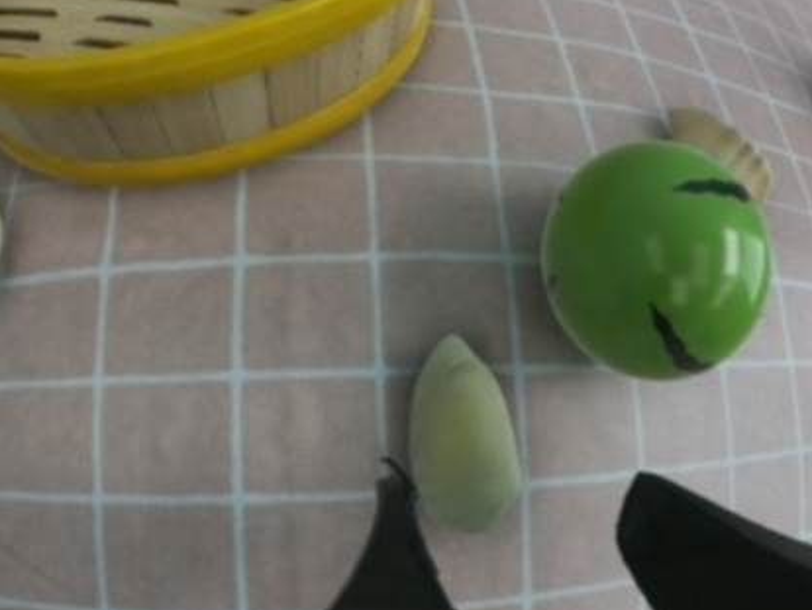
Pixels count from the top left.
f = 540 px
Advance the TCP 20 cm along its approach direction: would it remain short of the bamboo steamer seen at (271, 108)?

nope

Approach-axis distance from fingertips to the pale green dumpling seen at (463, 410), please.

4.0 cm

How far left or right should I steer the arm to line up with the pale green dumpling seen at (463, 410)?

left 0.7 cm

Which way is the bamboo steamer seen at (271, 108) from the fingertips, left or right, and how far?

left 6.3 cm

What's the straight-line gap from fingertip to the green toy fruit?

6.3 cm

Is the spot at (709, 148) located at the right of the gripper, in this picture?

yep

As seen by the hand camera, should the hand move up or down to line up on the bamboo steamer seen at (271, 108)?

up

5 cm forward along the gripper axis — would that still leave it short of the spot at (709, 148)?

yep

